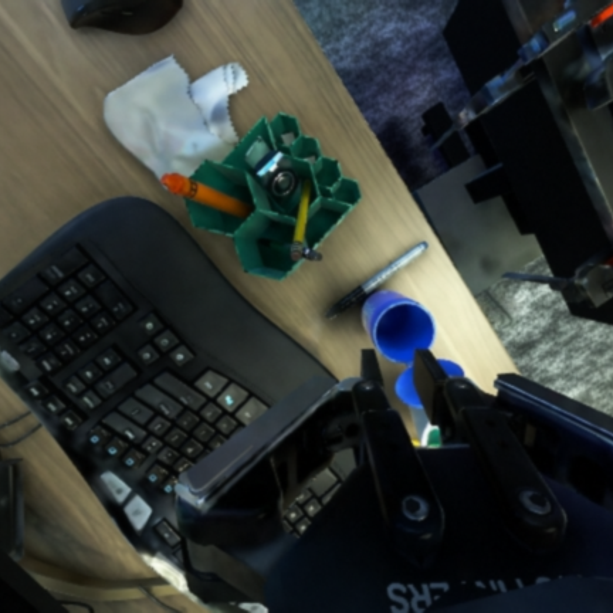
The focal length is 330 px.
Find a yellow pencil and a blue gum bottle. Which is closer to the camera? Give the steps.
Yellow pencil: pixel (305, 202), depth ≈ 28.6 cm
Blue gum bottle: pixel (402, 324), depth ≈ 36.8 cm
Comparison: 28.6 < 36.8
Closer: yellow pencil
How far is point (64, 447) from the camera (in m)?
0.308
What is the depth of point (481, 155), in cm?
97.9
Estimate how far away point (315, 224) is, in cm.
34.5
